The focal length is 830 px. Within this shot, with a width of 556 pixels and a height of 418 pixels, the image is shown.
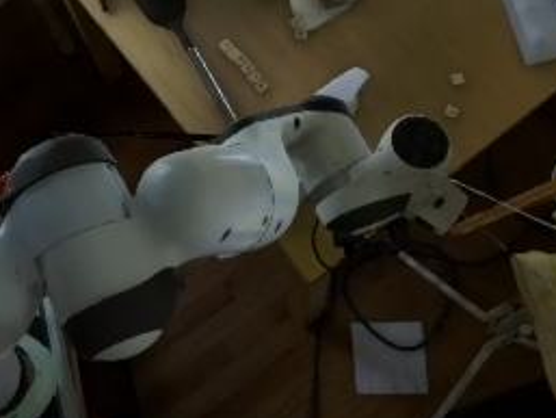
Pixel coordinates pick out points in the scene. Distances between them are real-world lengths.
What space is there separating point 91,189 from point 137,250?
0.070 m

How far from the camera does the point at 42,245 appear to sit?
739 millimetres

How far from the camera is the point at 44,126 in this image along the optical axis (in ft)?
7.245

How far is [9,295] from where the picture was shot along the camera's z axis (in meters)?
0.735

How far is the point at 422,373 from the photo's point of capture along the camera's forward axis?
2.041m

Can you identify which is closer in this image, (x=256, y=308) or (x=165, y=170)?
(x=165, y=170)

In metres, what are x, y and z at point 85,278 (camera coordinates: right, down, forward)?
(-0.169, 0.061, 0.725)

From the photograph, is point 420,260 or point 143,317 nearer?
point 143,317

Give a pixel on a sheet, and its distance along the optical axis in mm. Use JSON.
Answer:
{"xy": [396, 367], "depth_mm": 2045}

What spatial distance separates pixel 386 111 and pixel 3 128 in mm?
1220

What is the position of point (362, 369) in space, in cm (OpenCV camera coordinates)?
(19.3, 37.3, 204.4)

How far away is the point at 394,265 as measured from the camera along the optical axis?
2108mm

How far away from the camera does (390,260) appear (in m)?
2.110

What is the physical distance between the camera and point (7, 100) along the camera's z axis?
222.9 centimetres

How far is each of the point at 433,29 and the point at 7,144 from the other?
1252 millimetres

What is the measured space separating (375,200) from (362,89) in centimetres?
45.1

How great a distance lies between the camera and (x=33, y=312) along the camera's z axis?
766 millimetres

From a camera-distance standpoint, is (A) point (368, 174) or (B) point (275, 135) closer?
(B) point (275, 135)
